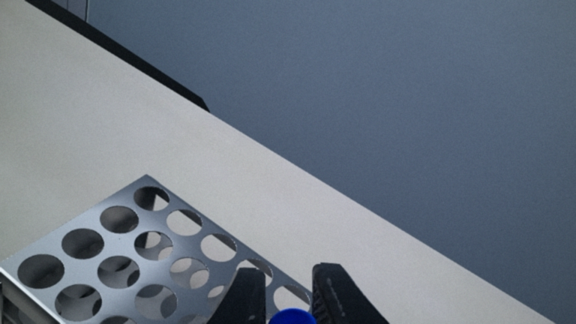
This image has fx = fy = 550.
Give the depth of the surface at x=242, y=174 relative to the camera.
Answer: approximately 50.8 centimetres
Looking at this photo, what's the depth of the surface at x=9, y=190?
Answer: approximately 41.4 centimetres
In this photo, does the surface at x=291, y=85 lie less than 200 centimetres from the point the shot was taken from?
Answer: yes
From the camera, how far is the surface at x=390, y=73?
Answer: approximately 77.5 centimetres
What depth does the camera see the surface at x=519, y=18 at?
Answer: approximately 65.9 centimetres
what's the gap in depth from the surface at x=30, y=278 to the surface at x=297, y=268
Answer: approximately 14.3 centimetres
